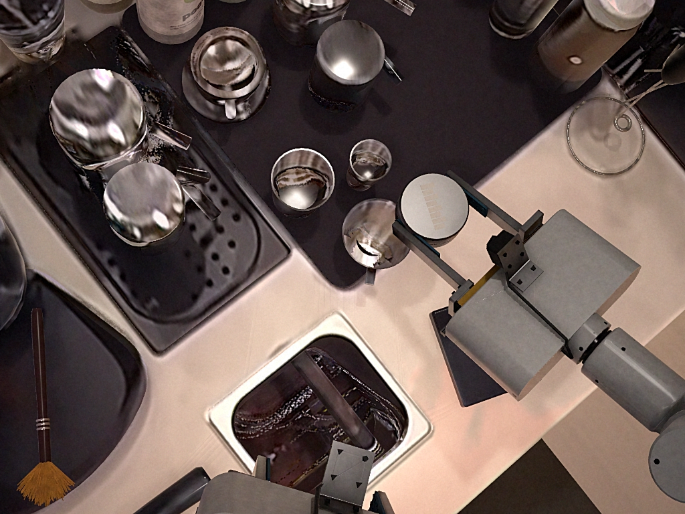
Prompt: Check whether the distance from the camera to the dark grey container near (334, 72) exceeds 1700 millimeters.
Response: No.

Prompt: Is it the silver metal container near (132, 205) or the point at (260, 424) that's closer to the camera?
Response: The silver metal container near (132, 205).

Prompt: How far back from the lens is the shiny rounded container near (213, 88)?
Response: 989 millimeters.

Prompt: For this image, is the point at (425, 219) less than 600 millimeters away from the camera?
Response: No.

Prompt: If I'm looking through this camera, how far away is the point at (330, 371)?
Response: 1168 millimeters.

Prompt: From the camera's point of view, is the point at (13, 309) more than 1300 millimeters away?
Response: No.

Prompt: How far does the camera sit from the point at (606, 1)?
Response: 915 millimeters.

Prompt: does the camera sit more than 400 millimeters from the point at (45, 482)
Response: Yes.

